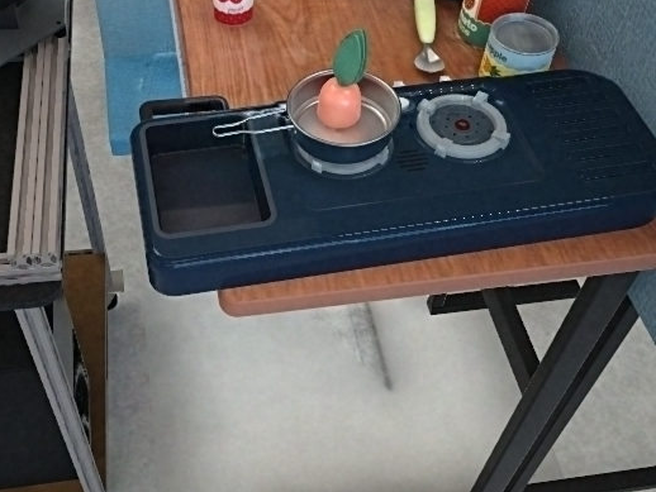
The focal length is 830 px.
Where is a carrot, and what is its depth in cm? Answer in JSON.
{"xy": [355, 55], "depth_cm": 67.7}
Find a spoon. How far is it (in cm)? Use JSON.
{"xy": [422, 9], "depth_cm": 90.3}
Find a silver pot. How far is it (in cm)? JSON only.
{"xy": [328, 147], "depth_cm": 68.9}
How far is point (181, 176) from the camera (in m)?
0.757
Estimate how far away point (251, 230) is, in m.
0.672
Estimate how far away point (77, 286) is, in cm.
133.0
